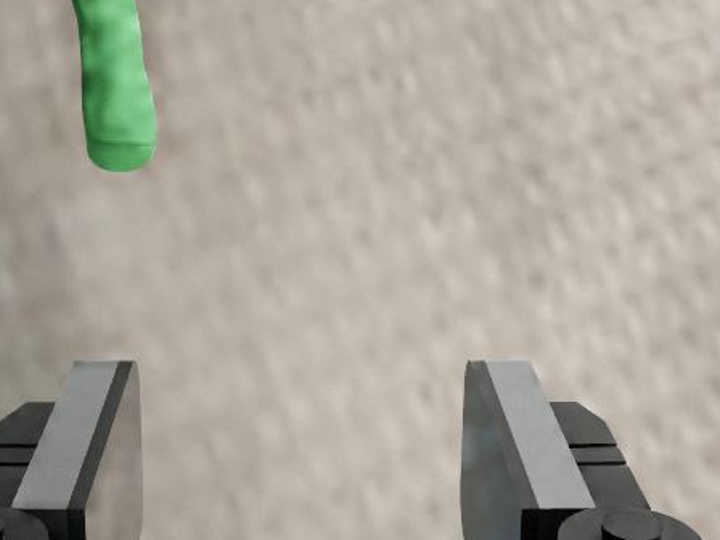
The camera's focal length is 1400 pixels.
Q1. How far back from the lens is the spot at pixel 272,264 (metres)? Round it. Just the number.
A1. 0.29

Q2. At what distance from the camera does the spot at pixel 701,203 appear (metres)? Round it. Just the number.
A2. 0.30

Q3. In the actual world, the spot at pixel 458,434 is how far from the spot at pixel 272,264 (metres)? Round it. Just the number.
A3. 0.05

Q4. distance camera the spot at pixel 421,130
Answer in metres. Round it. Just the number.
A4. 0.30

Q5. What's the distance between the spot at pixel 421,130 and the spot at pixel 701,203 (metres)? Round it. Just the number.
A5. 0.06

Q6. What's the range from the camera to the spot at pixel 458,434 (metres)? Round it. Just the number.
A6. 0.28

Q7. Distance from camera to the spot at pixel 484,137: does it exceed 0.2 m?
A7. Yes

Q8. What distance is the spot at pixel 410,47 from the camera at (metres)? Round it. Just the number.
A8. 0.31

